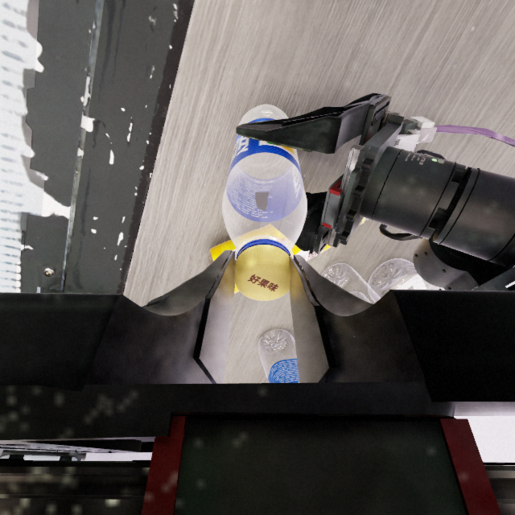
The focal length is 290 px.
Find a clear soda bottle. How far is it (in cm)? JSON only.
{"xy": [254, 169], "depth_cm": 17.8}
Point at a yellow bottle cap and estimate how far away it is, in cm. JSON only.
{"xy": [260, 265], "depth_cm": 13.7}
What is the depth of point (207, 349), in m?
0.088
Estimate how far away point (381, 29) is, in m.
0.301
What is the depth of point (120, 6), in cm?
23.9
